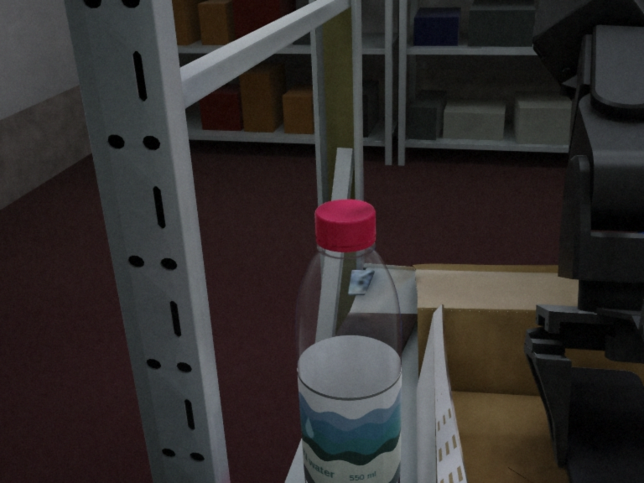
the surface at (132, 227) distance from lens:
0.356m.
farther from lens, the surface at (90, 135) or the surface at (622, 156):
The surface at (622, 156).
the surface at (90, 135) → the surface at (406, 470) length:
0.326m.
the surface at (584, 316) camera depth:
0.423m.
